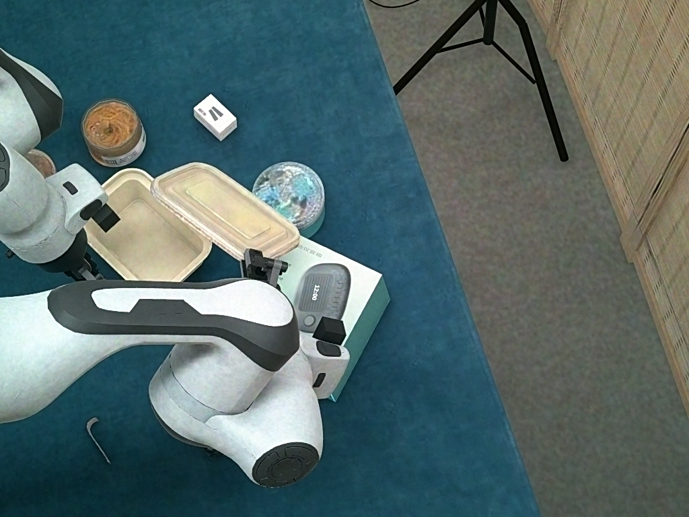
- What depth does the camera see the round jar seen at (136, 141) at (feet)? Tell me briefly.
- Close to 5.9 feet.
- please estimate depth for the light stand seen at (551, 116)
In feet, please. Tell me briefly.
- Close to 8.3 feet.
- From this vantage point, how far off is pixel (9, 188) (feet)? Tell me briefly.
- It's roughly 4.5 feet from the lens.
